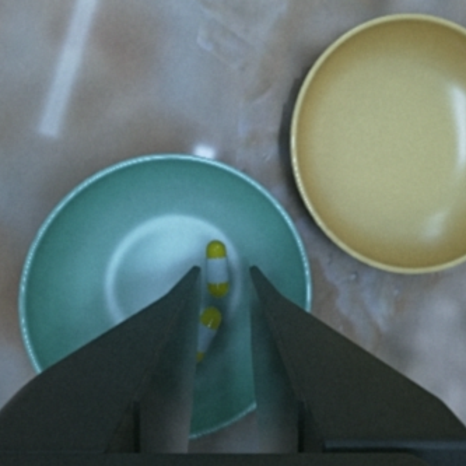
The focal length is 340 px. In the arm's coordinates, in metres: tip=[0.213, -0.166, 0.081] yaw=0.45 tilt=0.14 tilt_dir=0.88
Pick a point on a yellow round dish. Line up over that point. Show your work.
Yellow round dish: at (389, 102)
Going straight down, the gripper lands at: (223, 277)
Offset right in the picture ≈ 0.072 m
Offset up in the picture ≈ 0.069 m
Picture right, in the arm's axes = (cos(yaw), sin(yaw)) = (cos(0.45), sin(0.45)) = (0.900, 0.435)
Picture up, in the arm's axes = (-sin(yaw), cos(yaw)) = (-0.435, 0.900)
Move = offset right · picture right + offset up · picture up = 0.072 · (0.900, 0.435) + 0.069 · (-0.435, 0.900) = (0.035, 0.093) m
New position = tip + move = (0.213, -0.166) + (0.035, 0.093) = (0.248, -0.073) m
Length of the move = √(0.035² + 0.093²) = 0.099 m
Lined up already (within 0.02 m)? 0.099 ≥ 0.02, so no
